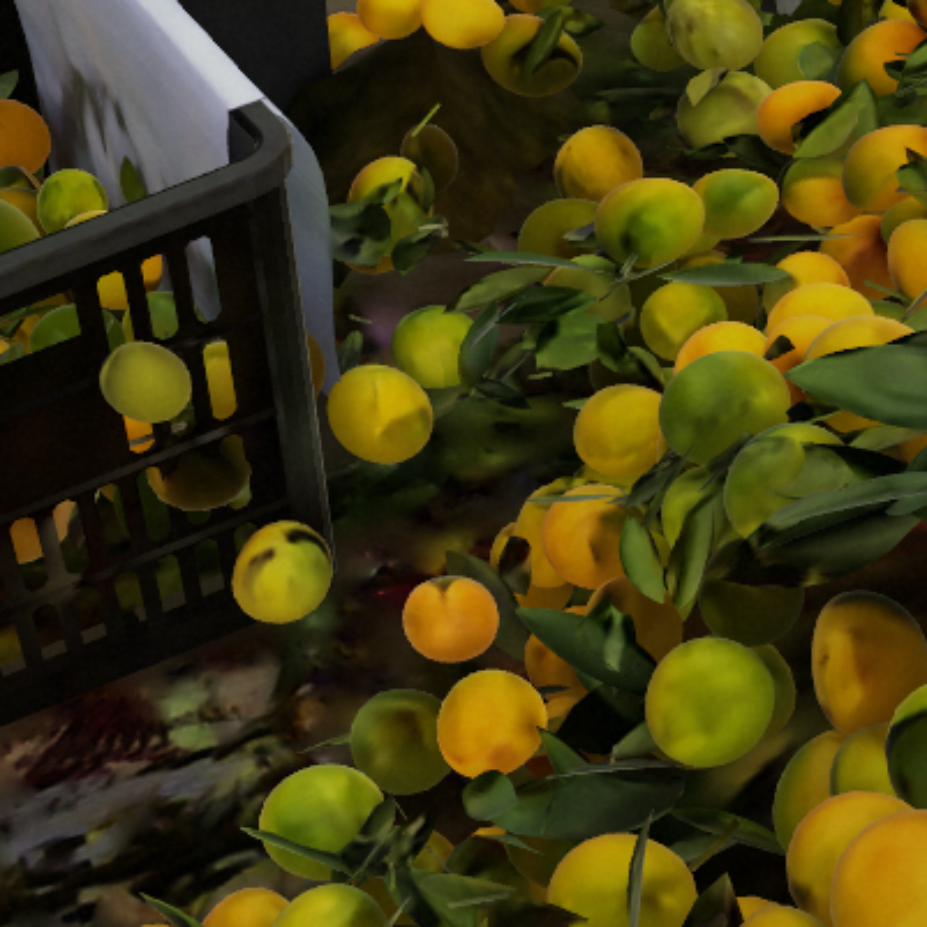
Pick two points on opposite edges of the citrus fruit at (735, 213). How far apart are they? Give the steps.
Real span ≈ 3.9 cm
Edges: (735, 169), (735, 238)
Apparent span = 238 - 169 = 69 px
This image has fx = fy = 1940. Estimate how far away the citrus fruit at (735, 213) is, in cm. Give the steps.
Distance from the camera = focal length * real span / apparent span = 1940 * 3.9 / 69 = 109.7 cm
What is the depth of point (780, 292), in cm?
105.5
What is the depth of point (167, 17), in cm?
104.4
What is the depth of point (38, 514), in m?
0.993
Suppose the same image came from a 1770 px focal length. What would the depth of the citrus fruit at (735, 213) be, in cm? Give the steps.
Distance from the camera = focal length * real span / apparent span = 1770 * 3.9 / 69 = 100.0 cm
